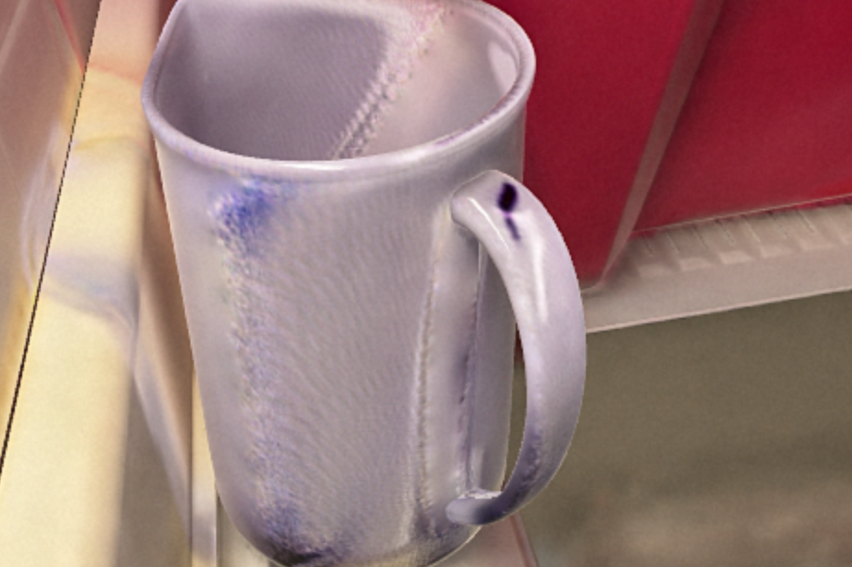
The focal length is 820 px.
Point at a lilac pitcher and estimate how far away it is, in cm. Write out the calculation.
Position in the image: (331, 385)
Edge pixels: (184, 304), (559, 233)
Apparent span = √((559 - 184)² + (304 - 233)²) = 382 px
Actual span ≈ 10.2 cm
Distance from the camera = focal length × actual span / apparent span = 820 × 10.2 / 382 = 21.9 cm
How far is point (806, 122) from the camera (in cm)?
32.2
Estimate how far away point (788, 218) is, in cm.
37.4
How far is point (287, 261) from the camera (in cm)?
19.5
